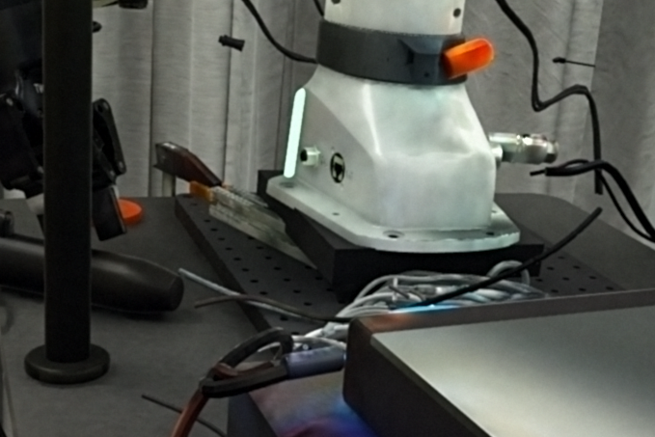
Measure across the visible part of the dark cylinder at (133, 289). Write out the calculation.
Physical size ≈ 3.8 cm
Edges: (129, 312), (140, 258)
Apparent size = √((140 - 129)² + (312 - 258)²) = 55 px
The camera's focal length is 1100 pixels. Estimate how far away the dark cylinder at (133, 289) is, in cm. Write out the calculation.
Depth = focal length × physical size / apparent size = 1100 × 3.8 / 55 = 76.0 cm
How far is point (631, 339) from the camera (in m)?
0.45
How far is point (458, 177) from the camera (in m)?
0.81
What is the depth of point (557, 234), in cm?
107.6
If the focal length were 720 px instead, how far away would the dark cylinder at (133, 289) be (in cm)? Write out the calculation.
Depth = focal length × physical size / apparent size = 720 × 3.8 / 55 = 49.7 cm
